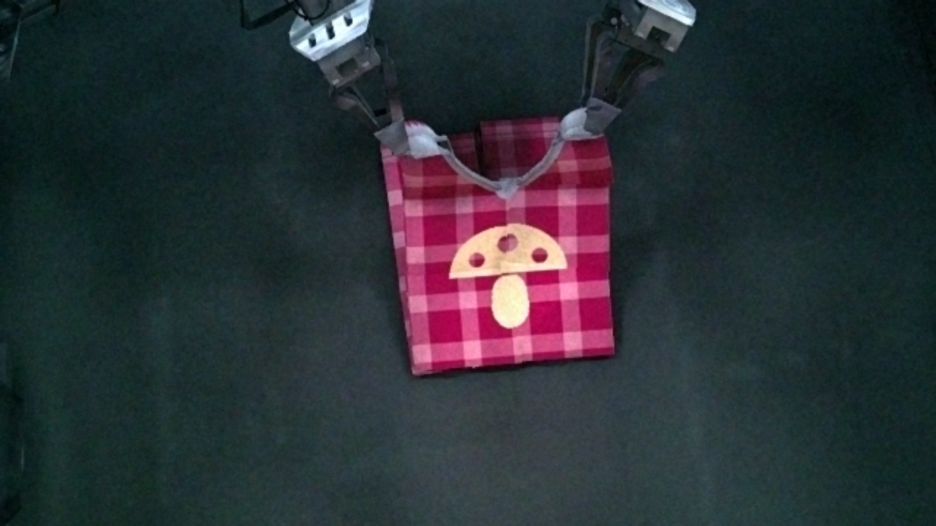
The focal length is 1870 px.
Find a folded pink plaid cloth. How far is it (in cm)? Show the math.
Position in the image: (476, 257)
Edges: (395, 250), (608, 227)
Size in pixels = sqrt((608 - 395)^2 + (250 - 227)^2) = 214 px
Real size ≈ 17.8 cm
Distance from the camera = focal length * real size / size in pixels = 1870 * 17.8 / 214 = 155.5 cm
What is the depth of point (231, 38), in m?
1.624
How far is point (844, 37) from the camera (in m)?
1.643
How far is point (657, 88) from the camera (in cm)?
161.5
